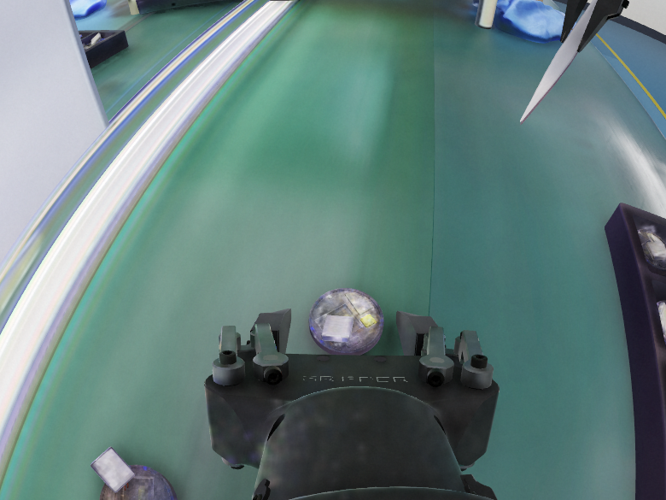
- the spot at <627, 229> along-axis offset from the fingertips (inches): 1.2
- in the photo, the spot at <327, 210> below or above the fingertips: above
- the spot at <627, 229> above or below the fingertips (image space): above
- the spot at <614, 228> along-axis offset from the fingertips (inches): 2.0
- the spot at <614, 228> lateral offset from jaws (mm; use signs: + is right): 217
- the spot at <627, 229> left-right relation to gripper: right
